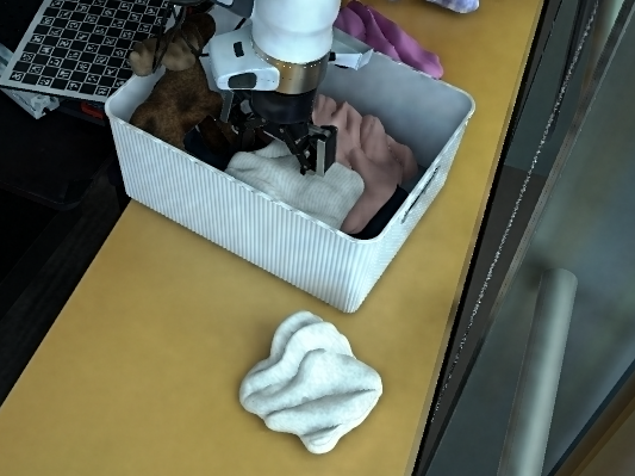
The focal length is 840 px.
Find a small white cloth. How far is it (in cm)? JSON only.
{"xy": [322, 389], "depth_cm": 94.3}
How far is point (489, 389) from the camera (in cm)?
111.9
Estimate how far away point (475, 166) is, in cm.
121.4
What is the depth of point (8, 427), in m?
0.926
